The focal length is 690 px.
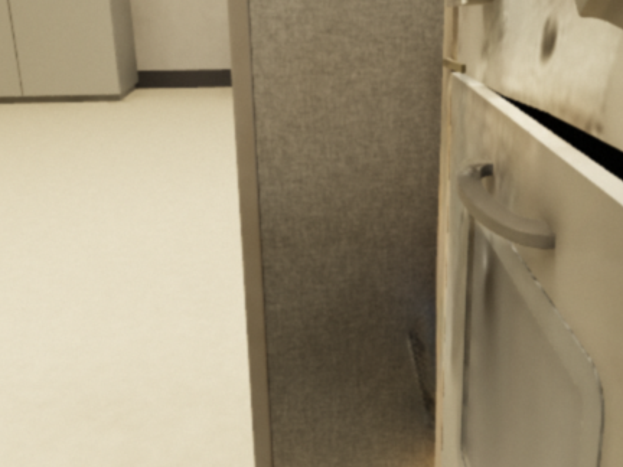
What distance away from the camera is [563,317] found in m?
0.230

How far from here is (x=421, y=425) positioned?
692 millimetres

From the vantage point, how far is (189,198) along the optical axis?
6.712 feet

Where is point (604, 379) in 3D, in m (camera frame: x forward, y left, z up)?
(0.195, -0.085, -0.043)

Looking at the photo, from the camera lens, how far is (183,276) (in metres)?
1.532

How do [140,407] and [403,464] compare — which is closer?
[403,464]

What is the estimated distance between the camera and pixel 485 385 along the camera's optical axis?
1.220ft

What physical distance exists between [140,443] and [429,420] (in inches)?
18.99

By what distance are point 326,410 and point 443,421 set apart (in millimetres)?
194

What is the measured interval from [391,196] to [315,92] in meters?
0.116

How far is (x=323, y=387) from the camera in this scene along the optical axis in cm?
67.5

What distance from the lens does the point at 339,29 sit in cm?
57.9

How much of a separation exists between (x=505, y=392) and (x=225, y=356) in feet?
3.028

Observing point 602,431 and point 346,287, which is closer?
point 602,431

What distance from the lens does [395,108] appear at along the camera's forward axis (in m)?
0.600

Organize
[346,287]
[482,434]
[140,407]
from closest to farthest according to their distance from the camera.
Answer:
[482,434], [346,287], [140,407]

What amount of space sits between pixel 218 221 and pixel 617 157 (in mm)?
1483

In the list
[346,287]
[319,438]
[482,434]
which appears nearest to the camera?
[482,434]

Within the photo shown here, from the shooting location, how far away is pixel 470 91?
367 millimetres

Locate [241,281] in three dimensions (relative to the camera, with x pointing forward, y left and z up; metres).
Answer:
(1.490, 0.143, -0.099)

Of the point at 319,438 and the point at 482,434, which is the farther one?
the point at 319,438

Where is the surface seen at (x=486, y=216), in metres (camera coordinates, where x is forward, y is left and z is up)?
(0.256, -0.066, 0.006)

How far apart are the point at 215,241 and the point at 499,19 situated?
142.9 centimetres
